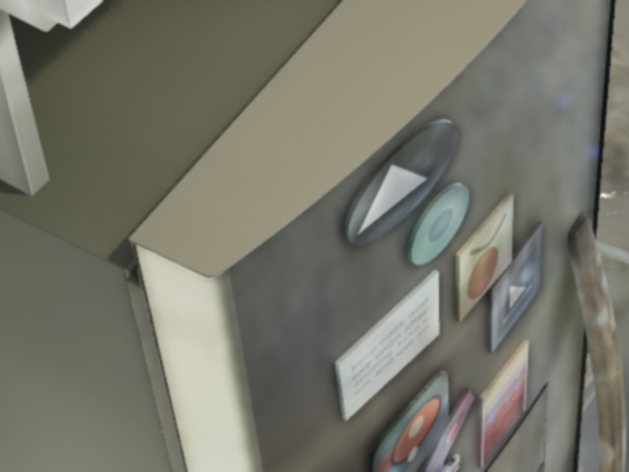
The camera sees the layered landscape magnet at (493, 404) at a depth of 1289 mm.
The note magnet at (410, 327) is at a depth of 1097 mm.
Between the oval magnet at (421, 426) and the white triangle magnet at (404, 180), the more distant from the lens is the oval magnet.
The range from the camera to the point at (387, 227) is 1005 mm.
